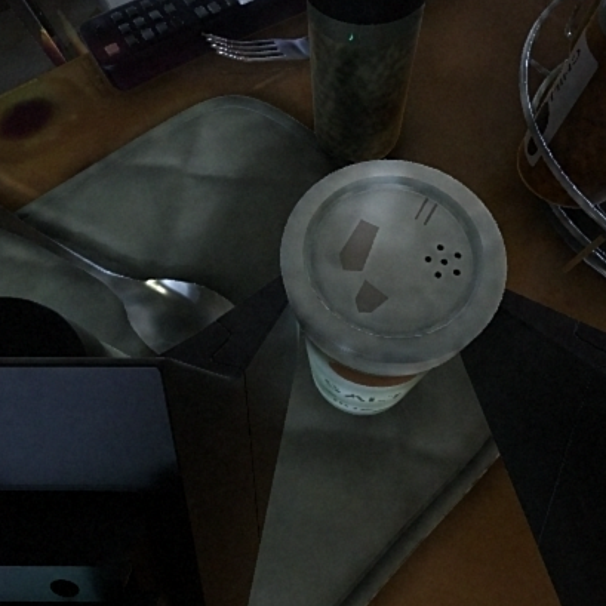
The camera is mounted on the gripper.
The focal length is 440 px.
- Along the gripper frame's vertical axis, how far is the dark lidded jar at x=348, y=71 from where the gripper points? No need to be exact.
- up by 5 cm
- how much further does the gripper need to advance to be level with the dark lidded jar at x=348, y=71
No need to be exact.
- 8 cm
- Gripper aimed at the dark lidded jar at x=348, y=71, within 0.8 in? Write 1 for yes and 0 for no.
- 0
